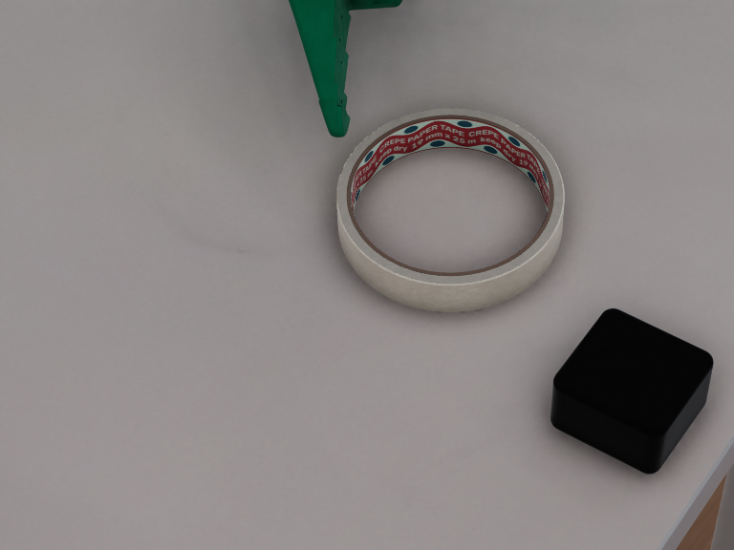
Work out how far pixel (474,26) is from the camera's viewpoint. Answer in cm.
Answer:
86.7 cm
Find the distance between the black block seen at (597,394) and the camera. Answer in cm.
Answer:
71.3 cm
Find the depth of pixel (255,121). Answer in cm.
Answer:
83.7 cm
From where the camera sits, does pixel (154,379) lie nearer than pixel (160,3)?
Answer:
yes
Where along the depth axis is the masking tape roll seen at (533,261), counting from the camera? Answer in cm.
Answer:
76.8 cm
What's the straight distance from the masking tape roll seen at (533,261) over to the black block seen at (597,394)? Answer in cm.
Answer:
7.6 cm
